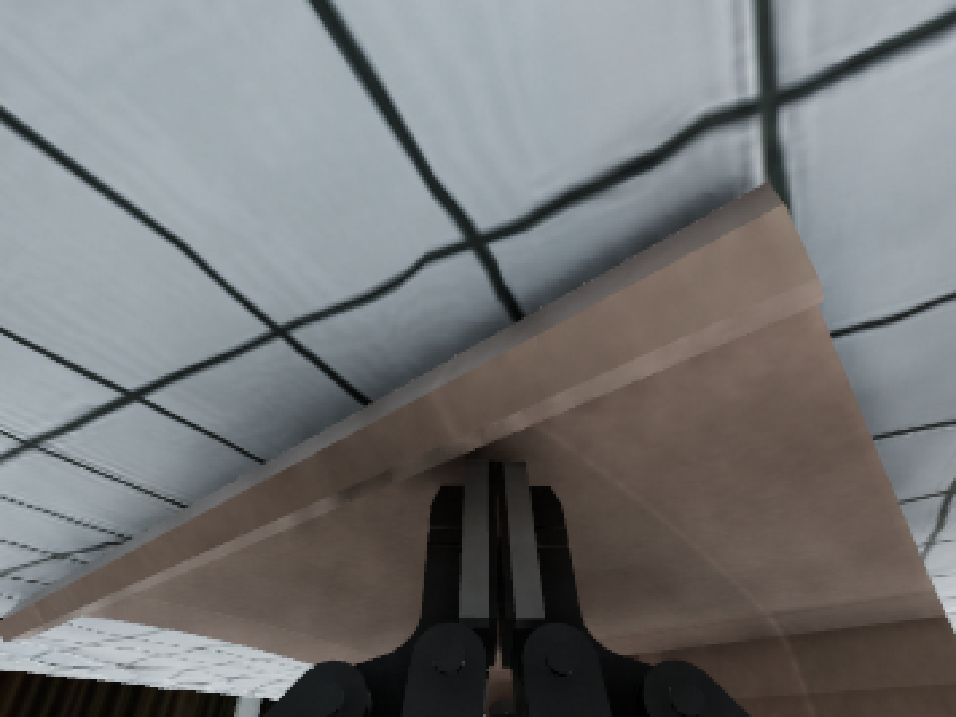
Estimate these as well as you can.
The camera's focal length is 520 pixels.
Moving straight along its axis, the tool tip reaches the level of the spot at (296, 605) after 33 mm.
The spot at (240, 608) lies ahead of the gripper tips, along the gripper axis, by 35 mm.
The spot at (261, 637) lies ahead of the gripper tips, along the gripper axis, by 44 mm.
